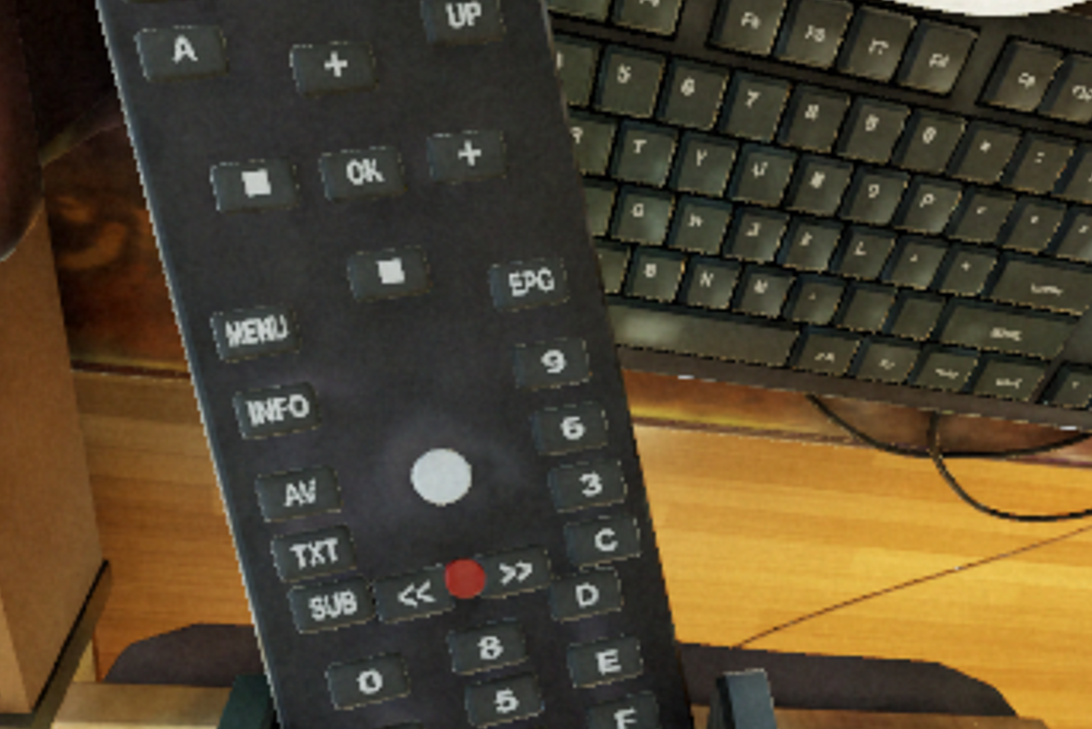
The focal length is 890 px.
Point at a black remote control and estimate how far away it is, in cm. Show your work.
Location: (332, 23)
Endpoints: (200, 411), (607, 307)
Span in pixels = √((607 − 200)² + (411 − 307)²) = 420 px
Real span ≈ 5.1 cm
Distance from the camera = focal length × real span / span in pixels = 890 × 5.1 / 420 = 10.8 cm
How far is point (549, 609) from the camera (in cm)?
11.5
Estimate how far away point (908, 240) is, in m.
0.293
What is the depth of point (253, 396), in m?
0.106
